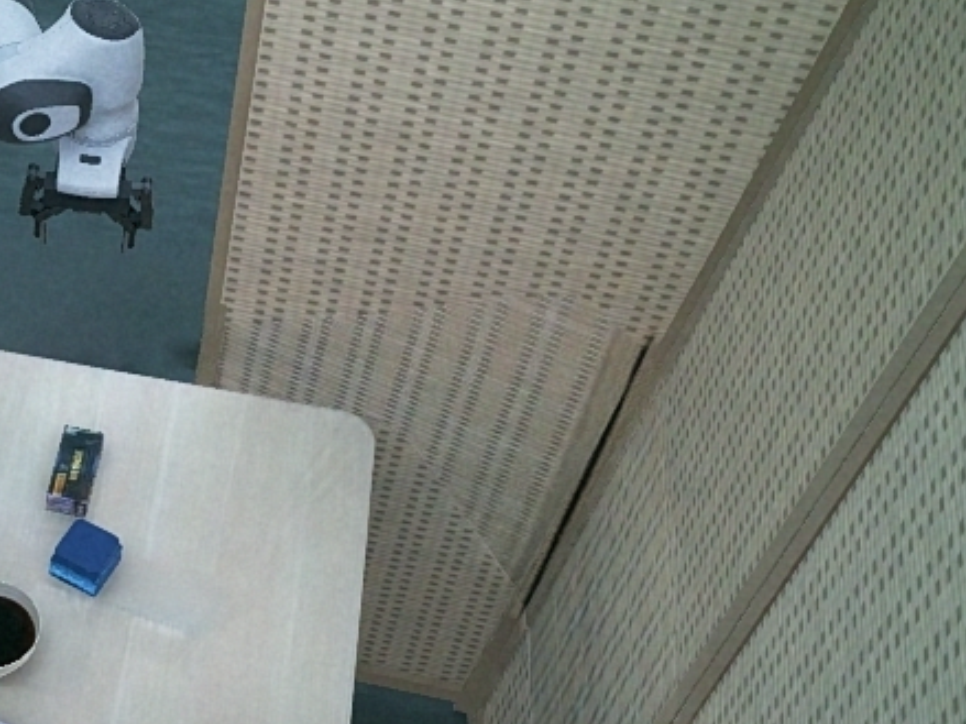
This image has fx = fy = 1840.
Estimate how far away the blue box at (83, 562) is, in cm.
215.6
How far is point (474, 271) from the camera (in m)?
2.20
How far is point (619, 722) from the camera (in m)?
2.19
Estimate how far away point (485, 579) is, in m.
2.69
